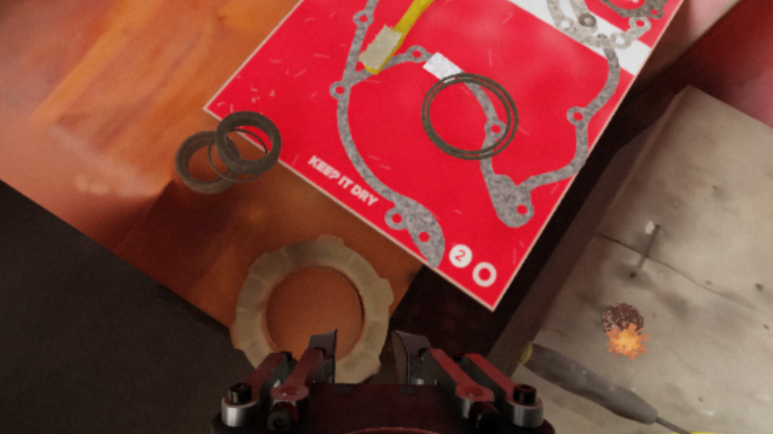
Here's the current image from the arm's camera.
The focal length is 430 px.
side-to-side offset of the black oil seal at (263, 121) from fingertips
Use cm. Reply in plain English.

The left/right displacement of the black oil seal at (263, 121) relative to the tool tip is 6.3 cm to the left.

Gripper needs to face the clutch friction plate at (373, 295). What's the shift across and up/down in cm? Reply in plain English.

Lining the jaws up with the clutch friction plate at (373, 295) requires a translation of 0.7 cm to the right and 1.4 cm up.

tell me up or down in the wrist image to point at the yellow handled brush at (390, 37)
Reply in plain English.

Aiming the end effector at the yellow handled brush at (390, 37) requires, in the camera image, a move up.

